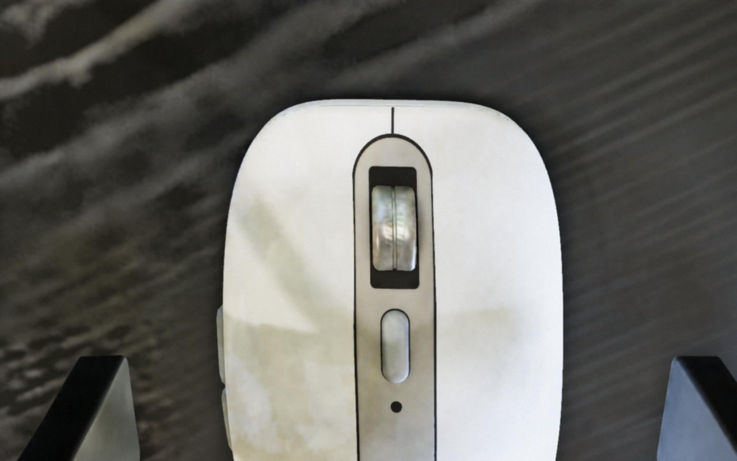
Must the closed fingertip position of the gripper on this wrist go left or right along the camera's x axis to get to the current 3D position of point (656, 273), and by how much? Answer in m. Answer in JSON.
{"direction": "right", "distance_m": 0.051}

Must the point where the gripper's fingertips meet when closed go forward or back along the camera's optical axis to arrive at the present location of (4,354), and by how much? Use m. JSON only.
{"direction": "forward", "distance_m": 0.021}

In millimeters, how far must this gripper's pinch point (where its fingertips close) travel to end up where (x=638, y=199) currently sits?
55

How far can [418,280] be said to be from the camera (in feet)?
0.443

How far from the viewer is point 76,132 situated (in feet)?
0.505

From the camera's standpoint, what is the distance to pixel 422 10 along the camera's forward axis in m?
0.145

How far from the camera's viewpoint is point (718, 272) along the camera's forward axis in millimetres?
164

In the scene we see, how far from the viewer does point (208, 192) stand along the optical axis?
15.8 centimetres

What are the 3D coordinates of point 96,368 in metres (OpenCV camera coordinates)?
(-0.041, 0.021, 0.129)

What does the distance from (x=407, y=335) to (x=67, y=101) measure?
74mm

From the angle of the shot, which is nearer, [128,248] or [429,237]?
[429,237]

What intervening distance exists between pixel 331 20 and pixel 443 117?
0.026m

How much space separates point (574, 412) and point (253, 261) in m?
0.079

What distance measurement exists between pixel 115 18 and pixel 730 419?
0.381 feet

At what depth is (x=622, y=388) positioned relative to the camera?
0.570 feet

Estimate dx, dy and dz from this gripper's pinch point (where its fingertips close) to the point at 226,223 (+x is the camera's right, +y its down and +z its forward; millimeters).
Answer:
(-32, -25, 10)

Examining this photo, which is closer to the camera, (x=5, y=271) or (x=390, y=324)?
(x=390, y=324)

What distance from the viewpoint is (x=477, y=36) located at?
14.7 cm

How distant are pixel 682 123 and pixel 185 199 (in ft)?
0.301

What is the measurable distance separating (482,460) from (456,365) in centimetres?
1.8

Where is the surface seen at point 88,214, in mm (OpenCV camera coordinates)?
(-53, -3, 160)

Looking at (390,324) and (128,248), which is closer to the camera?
(390,324)

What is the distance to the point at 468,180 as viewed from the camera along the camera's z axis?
0.138m

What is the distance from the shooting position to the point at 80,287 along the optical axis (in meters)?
0.165

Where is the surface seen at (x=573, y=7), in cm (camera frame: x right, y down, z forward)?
(3.5, -3.8, 14.5)
